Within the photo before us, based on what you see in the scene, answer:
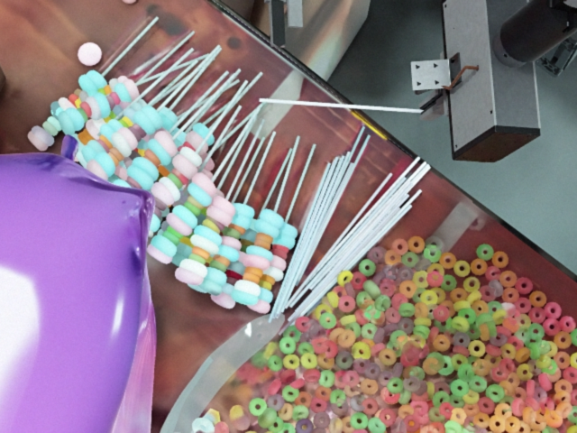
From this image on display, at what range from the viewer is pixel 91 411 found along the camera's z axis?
985 millimetres

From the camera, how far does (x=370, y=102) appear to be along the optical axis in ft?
6.823

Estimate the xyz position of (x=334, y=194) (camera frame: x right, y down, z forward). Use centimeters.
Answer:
(4.7, -2.3, 137.1)

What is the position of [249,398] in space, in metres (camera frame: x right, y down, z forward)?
(-0.039, 0.180, 1.324)

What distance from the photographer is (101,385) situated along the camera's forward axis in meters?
0.990

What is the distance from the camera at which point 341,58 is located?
2095 mm

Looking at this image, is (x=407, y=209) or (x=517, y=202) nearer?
(x=407, y=209)

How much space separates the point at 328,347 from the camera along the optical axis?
1.330 m

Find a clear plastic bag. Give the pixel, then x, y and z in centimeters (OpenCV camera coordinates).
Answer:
(212, 376), at (-7.4, 15.7, 130.4)

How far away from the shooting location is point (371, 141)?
1.390 meters

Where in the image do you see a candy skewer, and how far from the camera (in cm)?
(200, 199), 129.0 cm

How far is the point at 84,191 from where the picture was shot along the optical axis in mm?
1025

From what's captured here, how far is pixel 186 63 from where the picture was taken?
4.544ft

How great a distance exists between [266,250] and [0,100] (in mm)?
328

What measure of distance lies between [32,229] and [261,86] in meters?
0.455

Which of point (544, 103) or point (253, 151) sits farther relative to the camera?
point (544, 103)

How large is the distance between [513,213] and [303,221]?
0.748 metres

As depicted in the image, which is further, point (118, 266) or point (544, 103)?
point (544, 103)

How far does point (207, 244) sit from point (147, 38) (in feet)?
0.848
